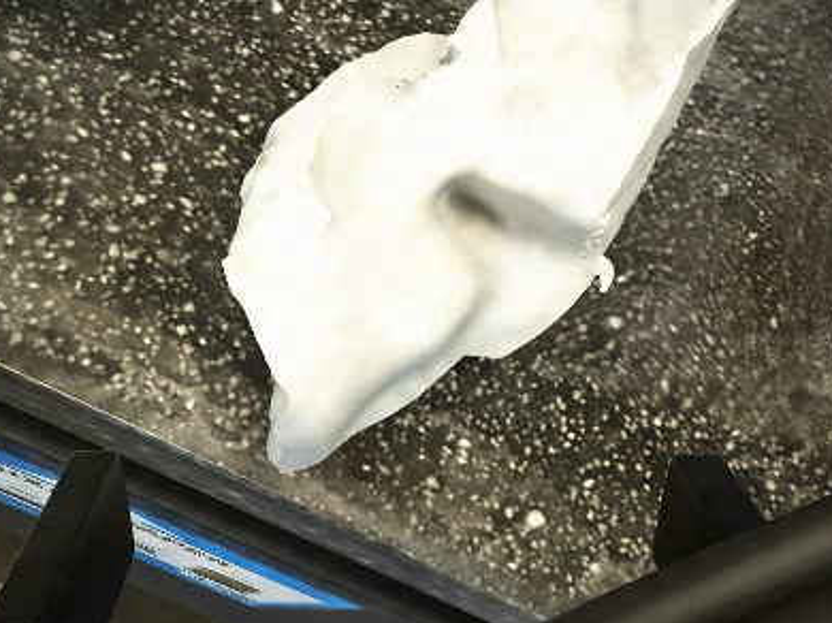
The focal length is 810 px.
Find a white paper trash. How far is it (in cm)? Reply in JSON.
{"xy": [368, 299], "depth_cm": 16.1}
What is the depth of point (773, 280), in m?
0.298
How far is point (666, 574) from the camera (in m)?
0.044
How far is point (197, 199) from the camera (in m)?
0.222
